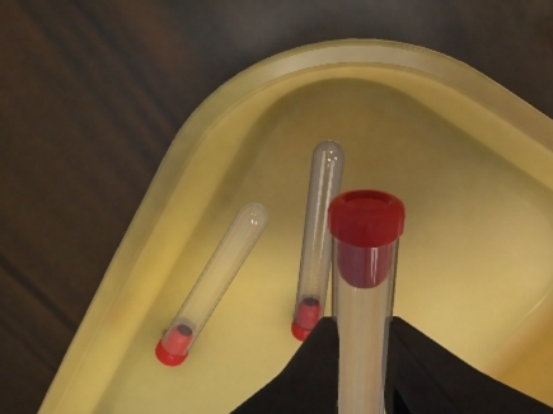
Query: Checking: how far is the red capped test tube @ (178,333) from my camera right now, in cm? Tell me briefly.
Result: The camera is separated from the red capped test tube @ (178,333) by 18.6 centimetres.
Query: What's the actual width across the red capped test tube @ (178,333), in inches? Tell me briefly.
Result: The real-world width of the red capped test tube @ (178,333) is close to 0.4 inches.
